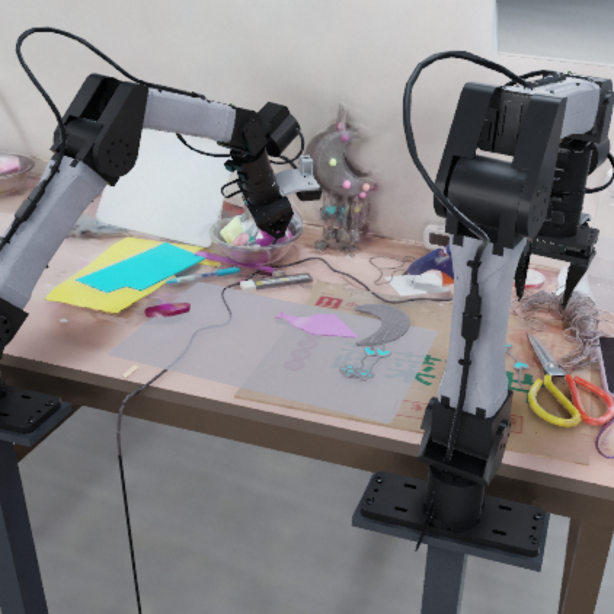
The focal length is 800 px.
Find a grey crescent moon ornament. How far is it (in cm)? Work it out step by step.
Position in the image: (332, 165)
Edge pixels: (333, 122), (349, 255)
Span in pixels = √((349 - 333)² + (255 - 122)²) = 134 px
Real span ≈ 24.8 cm
Depth = focal length · real span / span in pixels = 800 · 24.8 / 134 = 148.1 cm
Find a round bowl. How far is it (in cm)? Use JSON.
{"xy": [256, 258], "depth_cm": 141.1}
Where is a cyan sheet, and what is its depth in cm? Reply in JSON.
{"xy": [173, 262], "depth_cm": 141.4}
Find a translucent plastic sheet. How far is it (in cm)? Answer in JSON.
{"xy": [192, 347], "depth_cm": 117.1}
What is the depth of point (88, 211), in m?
1.61
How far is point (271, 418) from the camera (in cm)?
104.0
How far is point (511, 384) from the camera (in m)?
1.14
